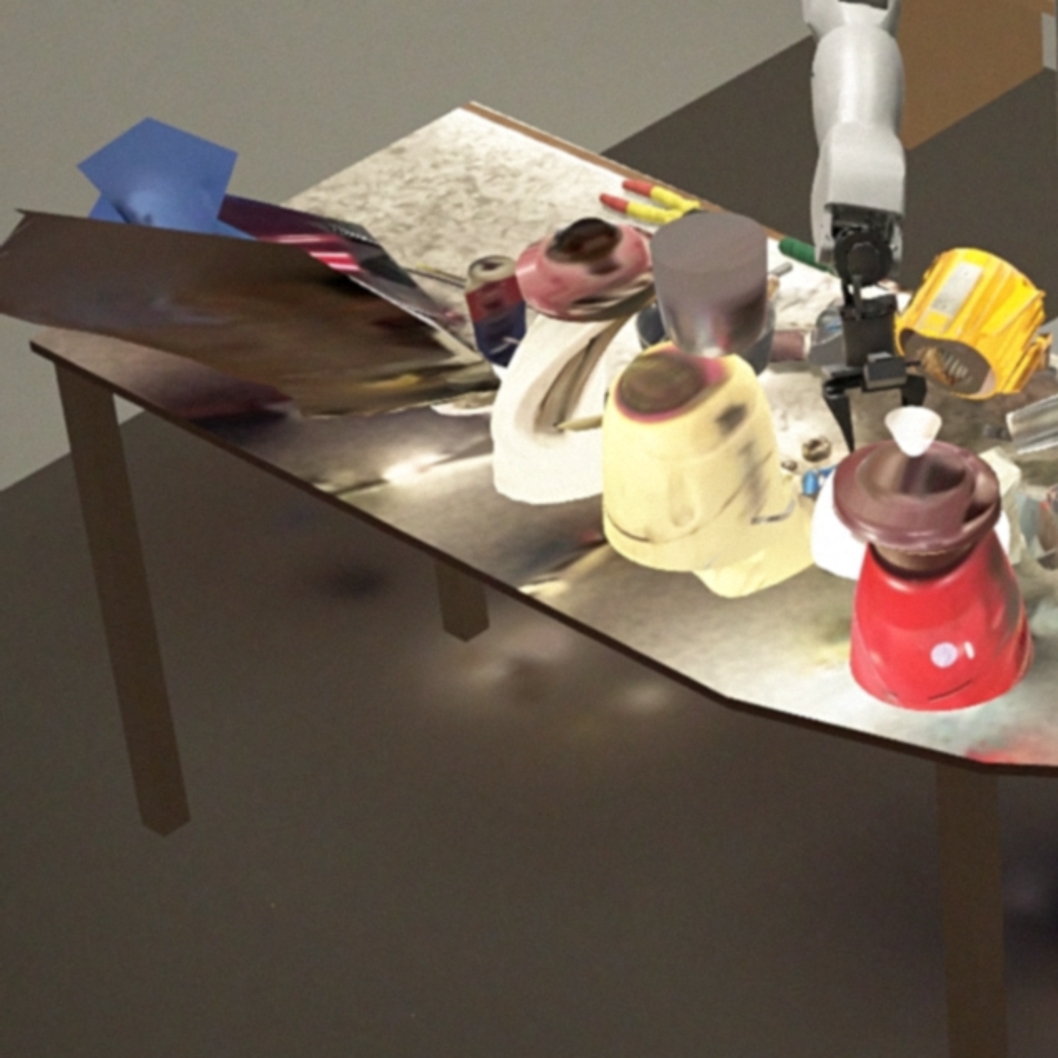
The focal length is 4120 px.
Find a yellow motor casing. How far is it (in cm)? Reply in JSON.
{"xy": [987, 334], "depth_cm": 460.8}
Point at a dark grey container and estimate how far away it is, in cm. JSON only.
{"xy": [713, 316], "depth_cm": 422.7}
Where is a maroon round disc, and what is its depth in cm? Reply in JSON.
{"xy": [916, 479], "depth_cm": 402.0}
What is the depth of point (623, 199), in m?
5.100
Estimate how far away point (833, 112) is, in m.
4.637
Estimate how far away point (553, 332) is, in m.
4.474
